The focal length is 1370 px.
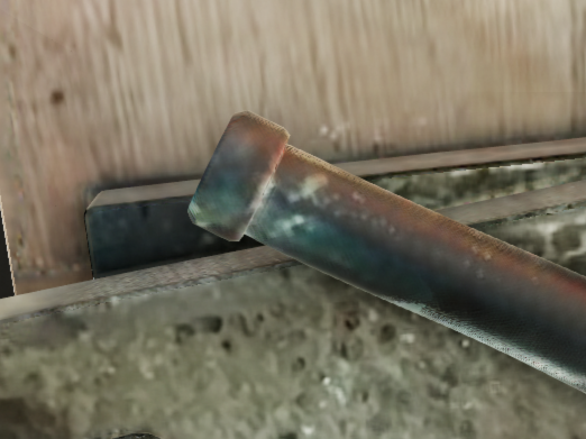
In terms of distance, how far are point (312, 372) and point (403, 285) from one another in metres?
0.036

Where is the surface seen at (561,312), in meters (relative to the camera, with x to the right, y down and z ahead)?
(0.052, 0.018, 0.262)

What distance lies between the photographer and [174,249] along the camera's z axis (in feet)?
0.985

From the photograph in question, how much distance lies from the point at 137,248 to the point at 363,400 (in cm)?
5.9

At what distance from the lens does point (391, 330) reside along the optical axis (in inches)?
11.21

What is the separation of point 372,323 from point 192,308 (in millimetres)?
37

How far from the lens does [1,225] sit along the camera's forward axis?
85.6 centimetres

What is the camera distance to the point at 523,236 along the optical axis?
27.8 cm

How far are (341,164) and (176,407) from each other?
0.213 feet

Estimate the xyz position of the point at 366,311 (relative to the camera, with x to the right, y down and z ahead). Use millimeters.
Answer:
(15, 19, 284)

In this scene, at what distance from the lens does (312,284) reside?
0.283m

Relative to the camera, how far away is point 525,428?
289mm

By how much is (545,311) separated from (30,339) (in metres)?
0.106

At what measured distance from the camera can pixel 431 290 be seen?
262 millimetres

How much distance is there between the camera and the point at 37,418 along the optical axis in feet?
0.960

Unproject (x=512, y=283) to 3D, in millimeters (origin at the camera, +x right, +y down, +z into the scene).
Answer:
(42, 12, 262)

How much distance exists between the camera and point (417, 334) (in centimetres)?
28.5
